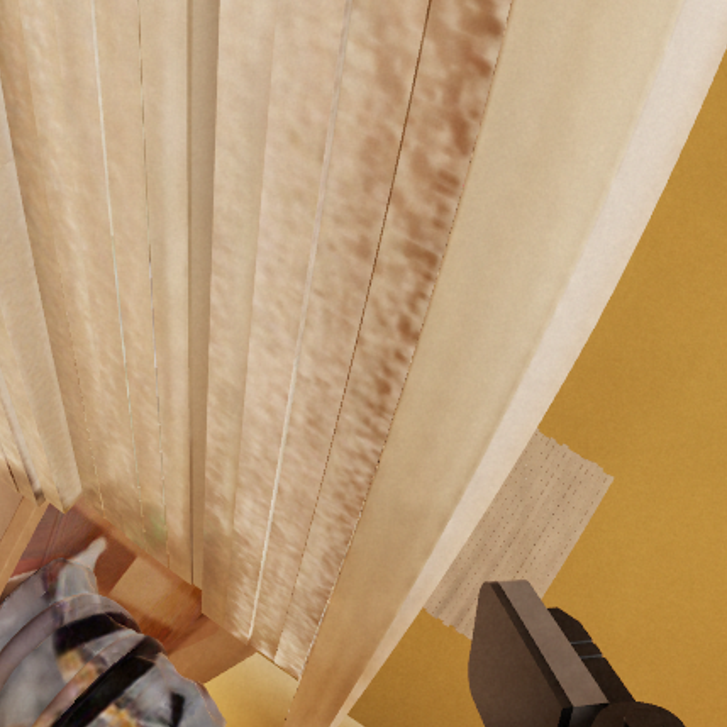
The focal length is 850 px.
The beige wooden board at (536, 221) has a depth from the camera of 6.0 centimetres.
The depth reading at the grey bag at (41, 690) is 73.9 centimetres.
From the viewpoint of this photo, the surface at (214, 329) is 16.5 centimetres away.
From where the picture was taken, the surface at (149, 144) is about 14.9 centimetres away.
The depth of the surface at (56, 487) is 27.8 centimetres.
